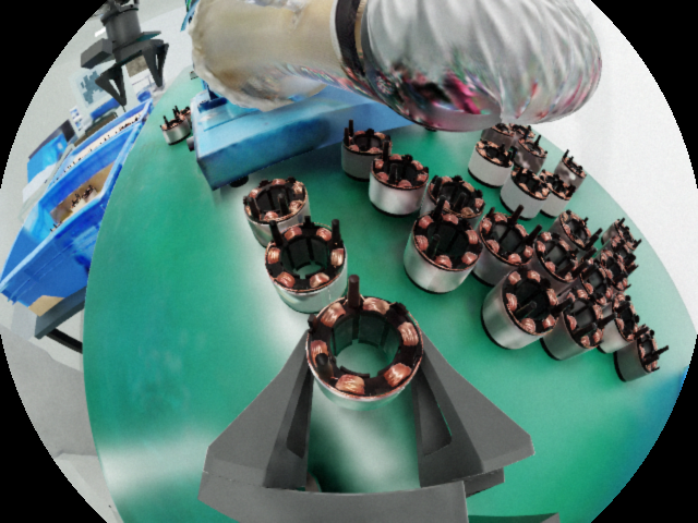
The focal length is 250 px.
**From the camera's point of view, is the blue bin at (71, 266) or the stator at (368, 324) farther away?**
blue bin

**Which is closest to the camera between the point at (281, 185) and the point at (291, 247)?**
point at (291, 247)

**distance camera the point at (529, 250)
I need it in mm.**
143

**How far off is the point at (209, 410) from whoever took this picture? I need it in mm.**
117

**Checking: how far is the point at (72, 233) from my camera right now? I need it in mm.**
245

